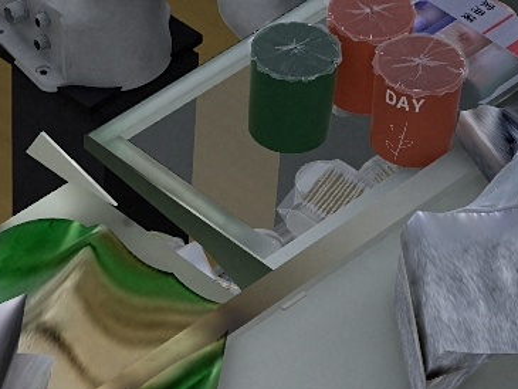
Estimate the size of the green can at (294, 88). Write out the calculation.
Real span ≈ 11.8 cm
Endpoints: (294, 17), (294, 152)
Span in the image = 152 - 17 = 135 px
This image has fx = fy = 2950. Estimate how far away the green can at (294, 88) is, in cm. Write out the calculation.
Distance = focal length * real span / span in the image = 2950 * 11.8 / 135 = 257.9 cm
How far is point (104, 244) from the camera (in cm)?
252.0
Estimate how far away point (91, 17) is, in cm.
300.3
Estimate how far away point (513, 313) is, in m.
2.281
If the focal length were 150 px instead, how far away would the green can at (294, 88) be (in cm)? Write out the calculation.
Distance = focal length * real span / span in the image = 150 * 11.8 / 135 = 13.1 cm
